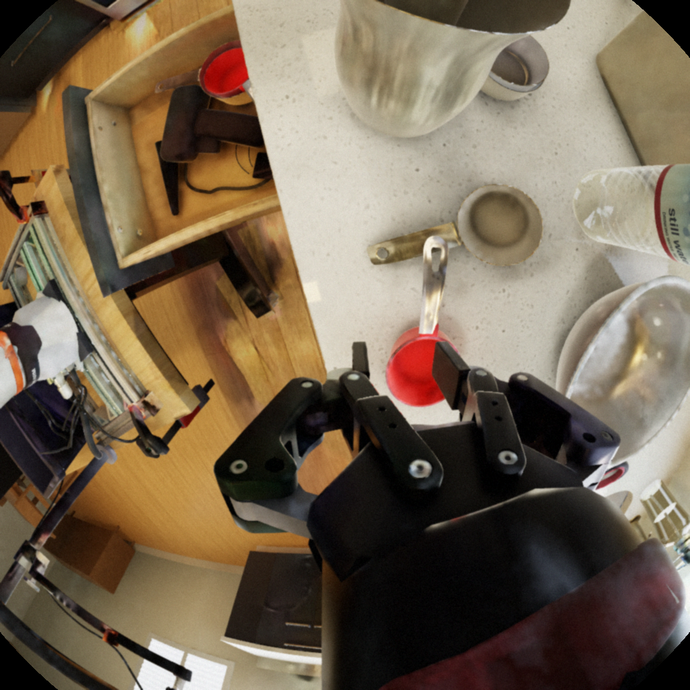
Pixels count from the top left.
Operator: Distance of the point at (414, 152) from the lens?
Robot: 193 mm or so.
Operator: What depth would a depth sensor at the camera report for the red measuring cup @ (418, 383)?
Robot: Looks like 268 mm.
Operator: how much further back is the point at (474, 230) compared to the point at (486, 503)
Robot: 147 mm behind.
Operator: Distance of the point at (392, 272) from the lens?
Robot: The camera is 234 mm from the point at (392, 272).
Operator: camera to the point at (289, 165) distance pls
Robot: Approximately 203 mm.
